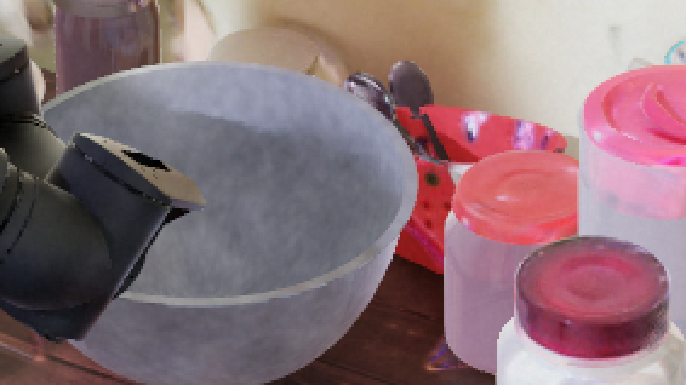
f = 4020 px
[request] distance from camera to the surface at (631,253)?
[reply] The depth is 2.70 m.
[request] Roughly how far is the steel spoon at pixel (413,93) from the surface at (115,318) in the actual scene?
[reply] It's about 0.36 m.
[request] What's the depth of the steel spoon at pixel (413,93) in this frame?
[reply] Around 3.03 m.
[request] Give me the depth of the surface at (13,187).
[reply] I'd estimate 2.43 m.
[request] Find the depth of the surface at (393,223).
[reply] Depth: 2.83 m.
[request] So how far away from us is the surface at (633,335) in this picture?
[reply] Maybe 2.64 m.
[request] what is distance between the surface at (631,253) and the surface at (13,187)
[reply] It comes to 0.48 m.
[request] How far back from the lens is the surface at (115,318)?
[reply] Looks like 2.79 m.
